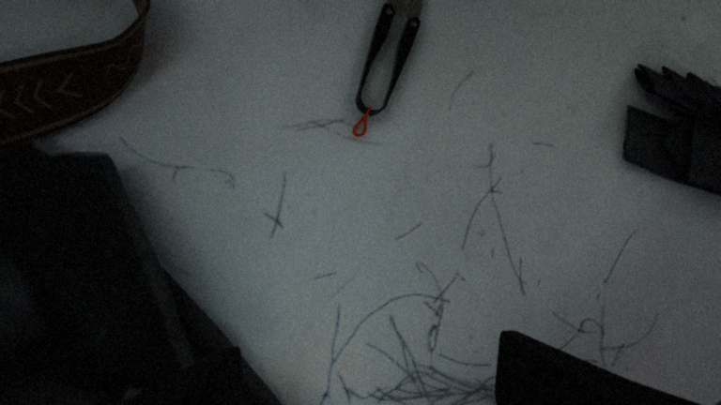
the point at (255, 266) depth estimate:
30.5 cm
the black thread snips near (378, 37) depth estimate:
34.8 cm
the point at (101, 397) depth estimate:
23.2 cm
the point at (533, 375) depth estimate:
8.2 cm
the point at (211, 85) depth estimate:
31.7 cm
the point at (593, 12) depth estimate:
42.0 cm
